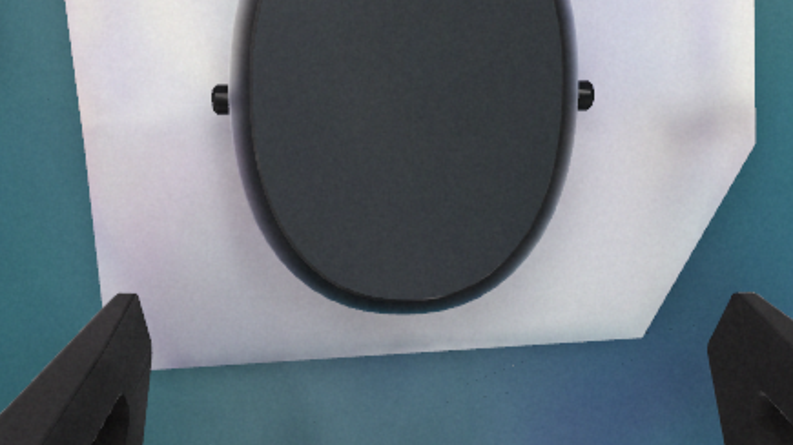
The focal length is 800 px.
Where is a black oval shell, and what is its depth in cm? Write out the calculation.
Location: (387, 185)
Edge pixels: (211, 97), (593, 97)
Span in the image = 593 - 211 = 382 px
True span: about 8.2 cm
Depth = focal length * true span / span in the image = 800 * 8.2 / 382 = 17.2 cm
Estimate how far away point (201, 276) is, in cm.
18.8
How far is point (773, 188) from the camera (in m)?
0.186
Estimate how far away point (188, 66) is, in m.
0.179
